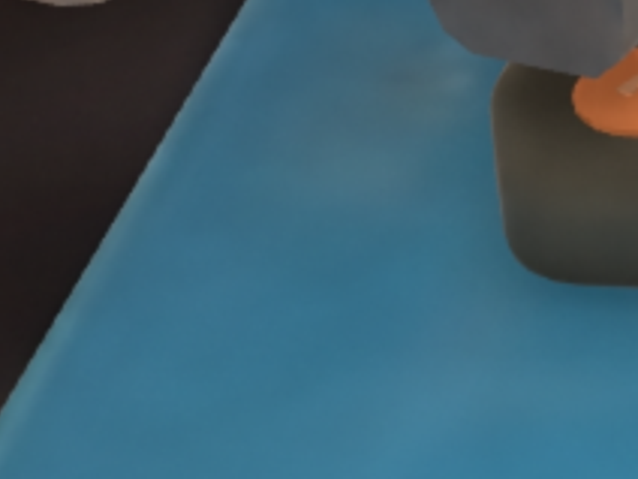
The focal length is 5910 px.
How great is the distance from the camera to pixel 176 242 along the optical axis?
18.58 inches

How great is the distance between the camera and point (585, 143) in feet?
1.504

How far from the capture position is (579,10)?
45.2 cm

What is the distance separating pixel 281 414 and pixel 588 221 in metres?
0.028

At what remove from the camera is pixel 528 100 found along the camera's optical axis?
1.524 feet

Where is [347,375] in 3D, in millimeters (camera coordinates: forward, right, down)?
(453, 2, 10)

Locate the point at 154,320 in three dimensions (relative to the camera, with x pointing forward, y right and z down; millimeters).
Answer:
(463, -13, 6)

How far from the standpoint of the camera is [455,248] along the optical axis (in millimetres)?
466

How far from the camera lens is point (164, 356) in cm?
45.8

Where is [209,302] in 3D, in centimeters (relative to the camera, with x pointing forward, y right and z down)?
(46.4, -0.9, 0.5)

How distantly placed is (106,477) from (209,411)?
0.011 m

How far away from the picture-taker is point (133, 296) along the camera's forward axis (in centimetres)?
46.6

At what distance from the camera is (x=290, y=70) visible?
1.614 ft

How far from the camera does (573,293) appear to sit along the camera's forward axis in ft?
1.503

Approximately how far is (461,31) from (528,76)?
10mm
